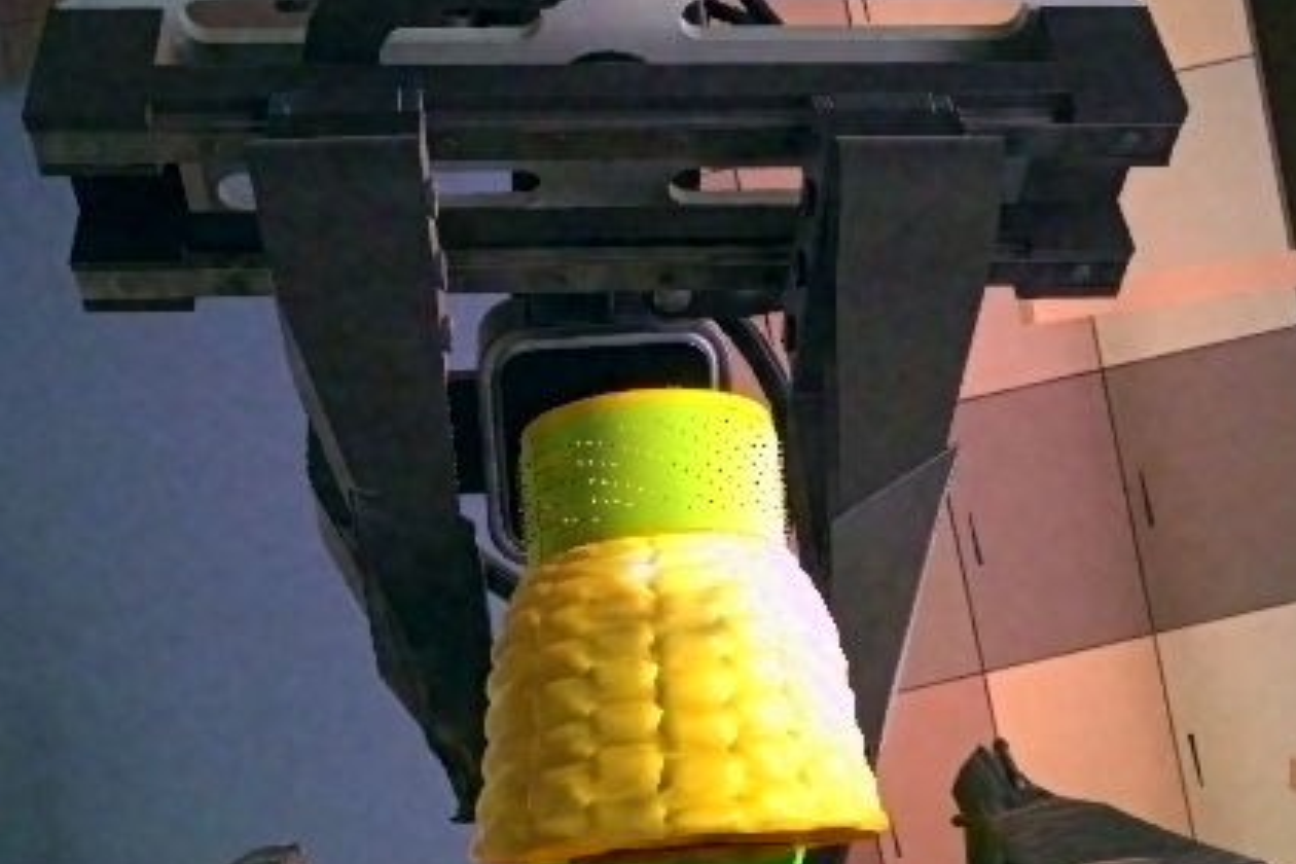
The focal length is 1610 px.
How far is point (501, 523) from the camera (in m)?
0.31
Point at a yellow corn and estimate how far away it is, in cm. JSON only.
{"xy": [689, 717], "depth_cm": 13.4}
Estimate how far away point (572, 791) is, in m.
0.13
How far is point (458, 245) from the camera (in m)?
0.23
